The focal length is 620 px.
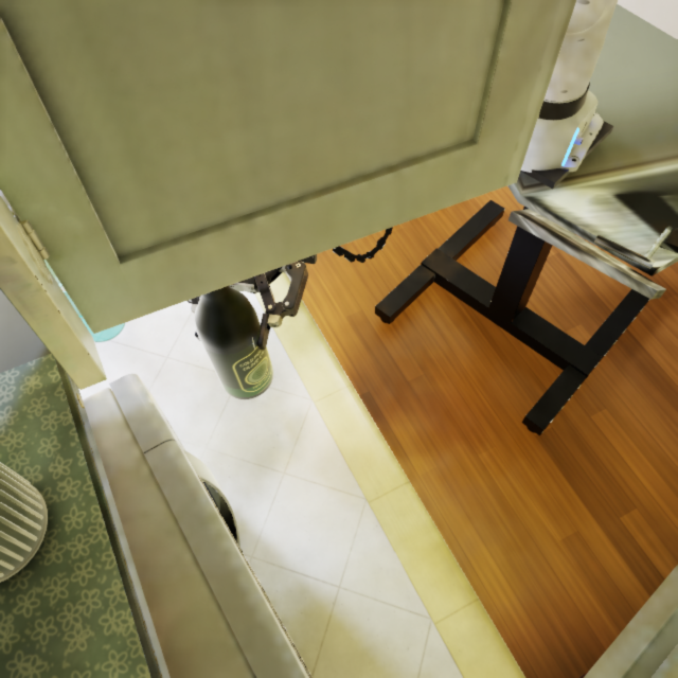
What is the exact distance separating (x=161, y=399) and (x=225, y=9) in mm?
596

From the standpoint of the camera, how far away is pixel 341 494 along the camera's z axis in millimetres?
774

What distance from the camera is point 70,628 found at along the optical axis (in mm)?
364

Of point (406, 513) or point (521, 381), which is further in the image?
point (521, 381)

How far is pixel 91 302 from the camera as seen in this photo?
46.6cm

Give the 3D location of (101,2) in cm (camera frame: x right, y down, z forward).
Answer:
(-11.9, -16.8, 31.0)

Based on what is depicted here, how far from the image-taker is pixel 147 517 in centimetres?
49.9

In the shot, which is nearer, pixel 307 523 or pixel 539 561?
pixel 307 523

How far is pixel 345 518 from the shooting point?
75.8 centimetres

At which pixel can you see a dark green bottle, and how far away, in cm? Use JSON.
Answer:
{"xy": [231, 351], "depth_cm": 66.1}

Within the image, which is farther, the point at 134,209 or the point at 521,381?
the point at 521,381

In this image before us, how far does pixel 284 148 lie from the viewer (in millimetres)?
437

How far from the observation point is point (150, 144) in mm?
388

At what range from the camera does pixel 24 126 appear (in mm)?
337

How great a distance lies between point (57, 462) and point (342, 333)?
152.8 cm

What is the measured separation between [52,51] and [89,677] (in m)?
0.340

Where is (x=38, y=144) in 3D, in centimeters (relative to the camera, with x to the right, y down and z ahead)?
(-16.8, -10.9, 34.8)

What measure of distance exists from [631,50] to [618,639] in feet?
4.522
